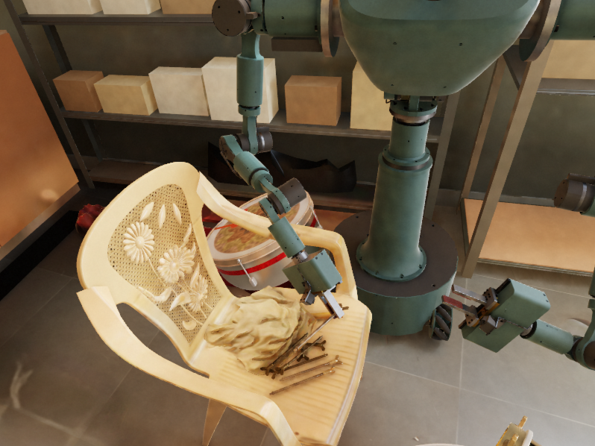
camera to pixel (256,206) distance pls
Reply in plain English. It's 173 cm away.
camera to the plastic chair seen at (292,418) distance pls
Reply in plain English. It's 89 cm away.
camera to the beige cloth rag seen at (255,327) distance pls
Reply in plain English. It's 106 cm away.
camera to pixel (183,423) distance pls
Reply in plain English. It's 128 cm away.
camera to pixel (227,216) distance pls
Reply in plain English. It's 111 cm away.
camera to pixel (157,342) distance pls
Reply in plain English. It's 153 cm away.
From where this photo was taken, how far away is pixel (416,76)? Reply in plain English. Approximately 87 cm.
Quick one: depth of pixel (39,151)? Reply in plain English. Around 209 cm.
